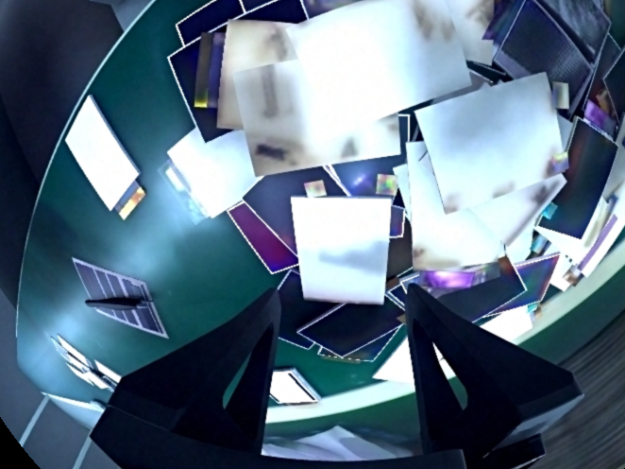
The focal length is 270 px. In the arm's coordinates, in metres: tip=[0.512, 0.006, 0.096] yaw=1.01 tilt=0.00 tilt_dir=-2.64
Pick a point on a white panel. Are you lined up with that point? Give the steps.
White panel: pixel (336, 234)
Spot straight below the gripper: (342, 263)
Error right in the image ≈ -0.002 m
Error up in the image ≈ 0.016 m
Image right, in the arm's axes = (cos(yaw), sin(yaw)) = (cos(1.01), sin(1.01)) = (0.532, 0.847)
Image up, in the arm's axes = (-sin(yaw), cos(yaw)) = (-0.847, 0.532)
Move = error right × image right + error up × image up = -0.002 × (0.532, 0.847) + 0.016 × (-0.847, 0.532) = (-0.015, 0.007) m
New position = tip + move = (0.512, 0.006) + (-0.015, 0.007) = (0.497, 0.013) m
Distance to move = √((-0.015)² + 0.007²) = 0.017 m
Lined up (within 0.02 m)? 0.017 < 0.02, so yes
